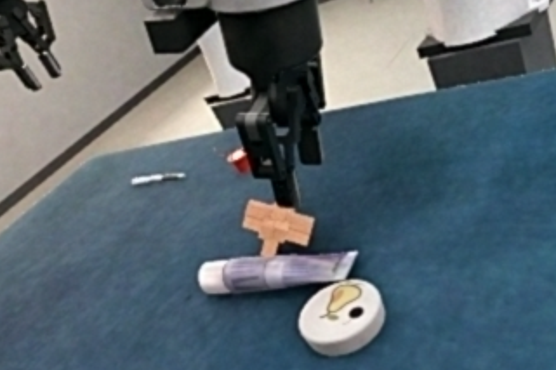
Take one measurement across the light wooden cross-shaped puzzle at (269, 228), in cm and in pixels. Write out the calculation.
True size ≈ 7.1 cm
Edge pixels: (243, 222), (309, 239)
Size in the image = √((309 - 243)² + (239 - 222)²) = 68 px
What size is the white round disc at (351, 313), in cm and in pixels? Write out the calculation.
True size ≈ 6.9 cm
Edge pixels: (304, 337), (380, 299)
Size in the image = √((380 - 304)² + (337 - 299)²) = 85 px
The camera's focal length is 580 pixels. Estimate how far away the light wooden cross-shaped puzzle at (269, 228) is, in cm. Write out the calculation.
Depth = focal length × true size / size in the image = 580 × 7.1 / 68 = 60.6 cm
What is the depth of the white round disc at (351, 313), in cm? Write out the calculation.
Depth = focal length × true size / size in the image = 580 × 6.9 / 85 = 47.1 cm
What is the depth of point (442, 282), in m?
0.477
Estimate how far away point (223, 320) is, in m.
0.571
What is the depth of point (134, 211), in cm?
91.4
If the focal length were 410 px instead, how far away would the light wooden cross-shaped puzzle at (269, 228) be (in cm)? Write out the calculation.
Depth = focal length × true size / size in the image = 410 × 7.1 / 68 = 42.8 cm
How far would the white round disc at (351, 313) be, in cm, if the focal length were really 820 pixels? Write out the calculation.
Depth = focal length × true size / size in the image = 820 × 6.9 / 85 = 66.6 cm
